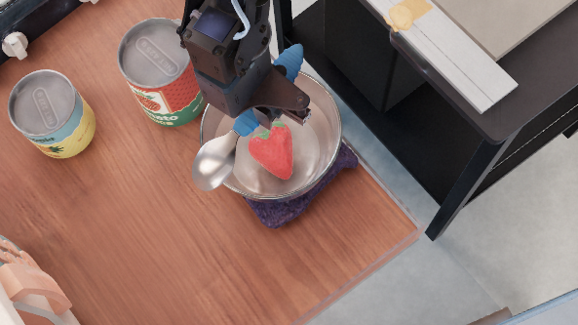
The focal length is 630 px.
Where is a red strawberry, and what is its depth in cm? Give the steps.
Pixel: (278, 158)
Opposite edges: (263, 131), (291, 173)
Span in pixels = sqrt((291 - 263)^2 + (173 - 131)^2) = 50 px
True span ≈ 4.4 cm
Distance = focal length * true span / span in pixels = 630 * 4.4 / 50 = 55.4 cm
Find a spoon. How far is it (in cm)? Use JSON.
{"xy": [213, 174], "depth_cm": 49.0}
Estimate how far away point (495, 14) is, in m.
0.57
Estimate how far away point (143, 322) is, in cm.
56.8
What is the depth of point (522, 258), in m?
1.21
